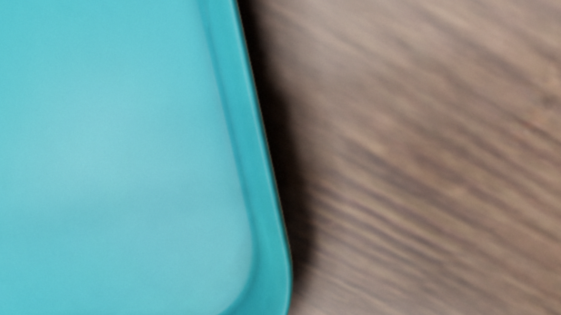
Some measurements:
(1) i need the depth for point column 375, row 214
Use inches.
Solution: about 7.4 in
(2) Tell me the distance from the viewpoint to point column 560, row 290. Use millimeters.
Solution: about 181 mm
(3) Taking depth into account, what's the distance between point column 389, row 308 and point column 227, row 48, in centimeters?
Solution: about 9.2 cm
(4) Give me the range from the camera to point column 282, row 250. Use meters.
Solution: about 0.177 m
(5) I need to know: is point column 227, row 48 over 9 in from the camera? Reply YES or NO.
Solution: NO
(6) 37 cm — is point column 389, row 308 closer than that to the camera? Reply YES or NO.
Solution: YES
